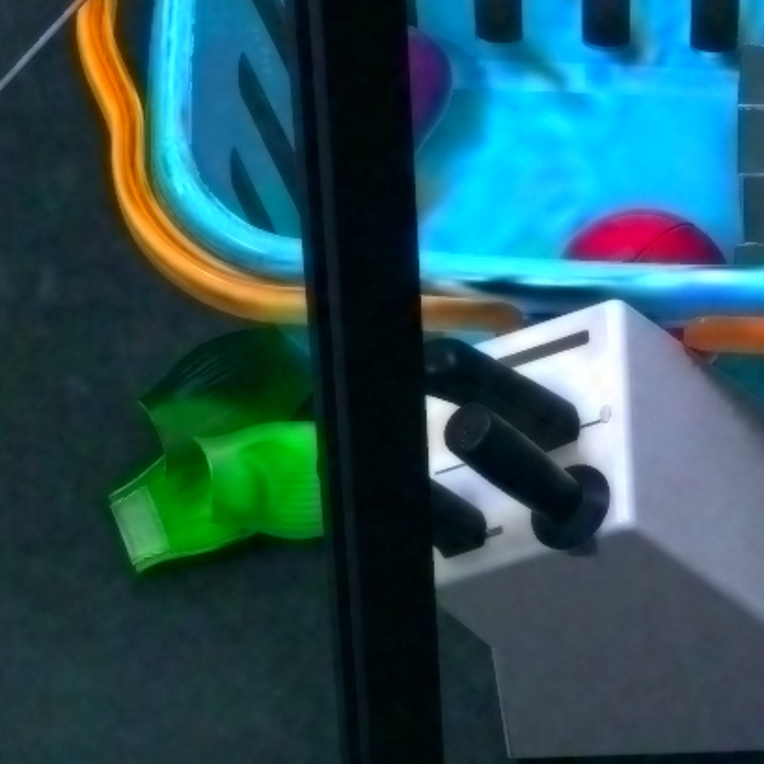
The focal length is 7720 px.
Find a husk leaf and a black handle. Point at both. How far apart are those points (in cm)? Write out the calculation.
Husk leaf: at (235, 381), depth ≈ 215.1 cm
Black handle: at (533, 474), depth ≈ 199.1 cm
Gap across the image ≈ 9.3 cm
Depth gap = 215.1 − 199.1 = 16.0 cm
Straight-line distance = √(gap across the image² + depth gap²) = √(9.3² + 16.0²) = 18.5 cm
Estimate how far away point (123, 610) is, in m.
2.142
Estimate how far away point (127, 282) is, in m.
2.197
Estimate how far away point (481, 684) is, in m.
2.133
